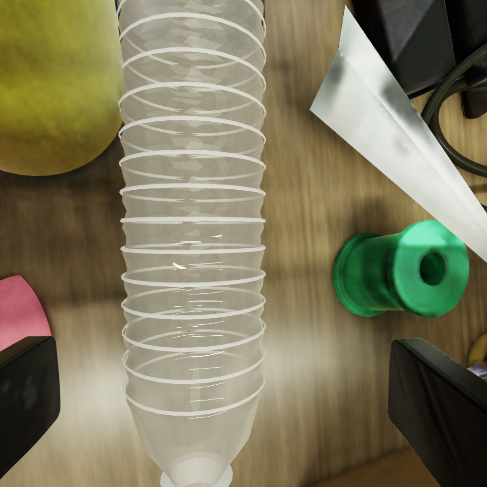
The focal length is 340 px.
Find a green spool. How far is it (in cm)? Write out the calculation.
Position in the image: (423, 265)
Endpoints: (393, 234), (409, 313)
Span in pixels = √((409 − 393)² + (313 − 234)²) = 81 px
Real span ≈ 4.2 cm
Distance from the camera = focal length × real span / span in pixels = 340 × 4.2 / 81 = 17.6 cm
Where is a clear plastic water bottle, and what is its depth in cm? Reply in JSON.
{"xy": [175, 152], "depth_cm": 11.4}
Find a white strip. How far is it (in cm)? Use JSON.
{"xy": [380, 115], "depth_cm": 14.9}
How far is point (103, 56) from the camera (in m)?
0.09
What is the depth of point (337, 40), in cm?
19.3
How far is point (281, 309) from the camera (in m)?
0.19
